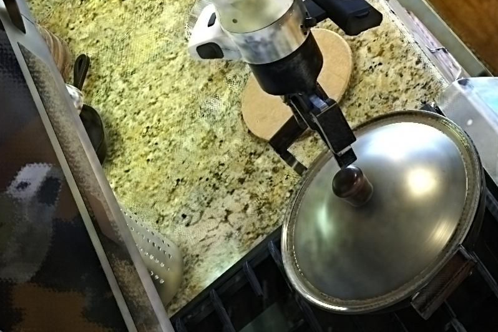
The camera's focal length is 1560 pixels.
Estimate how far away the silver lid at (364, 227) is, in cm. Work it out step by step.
Real size: about 26.9 cm
Edge pixels: (302, 297), (457, 126)
Apparent size = sqrt((457 - 302)^2 + (297 - 126)^2) = 231 px
Distance from the camera = focal length * real size / apparent size = 1560 * 26.9 / 231 = 181.7 cm
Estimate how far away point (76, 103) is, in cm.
208.5
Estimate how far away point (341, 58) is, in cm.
212.5
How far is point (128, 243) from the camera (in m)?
1.351
